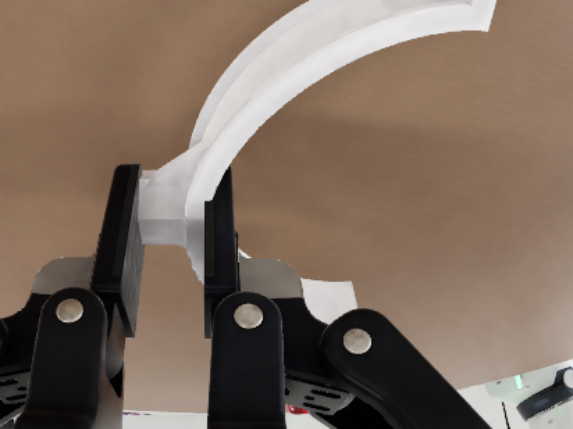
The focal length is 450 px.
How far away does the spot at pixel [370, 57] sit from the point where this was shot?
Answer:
13.5 cm or so.
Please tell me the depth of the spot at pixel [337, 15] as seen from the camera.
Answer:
Its depth is about 8.0 cm.
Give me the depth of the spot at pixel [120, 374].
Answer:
That's 8.6 cm.
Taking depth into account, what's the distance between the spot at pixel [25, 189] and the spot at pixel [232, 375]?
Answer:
My estimate is 13.3 cm.
